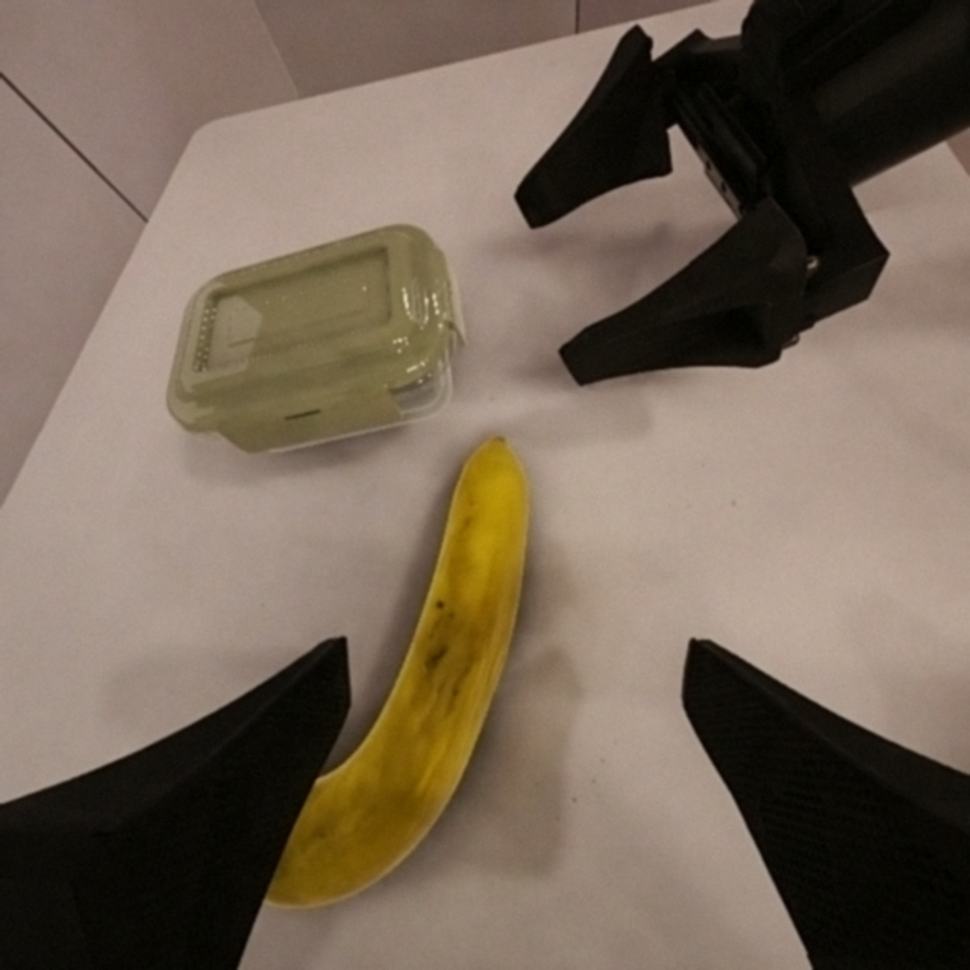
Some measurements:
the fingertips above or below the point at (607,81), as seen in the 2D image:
Below
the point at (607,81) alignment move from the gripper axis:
4 centimetres right; 22 centimetres up
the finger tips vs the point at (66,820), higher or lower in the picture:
Higher
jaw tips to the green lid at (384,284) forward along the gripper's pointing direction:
9 centimetres
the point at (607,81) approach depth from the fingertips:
9 centimetres
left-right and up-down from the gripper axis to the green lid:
6 centimetres left; 13 centimetres up
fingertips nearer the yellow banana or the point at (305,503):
The yellow banana
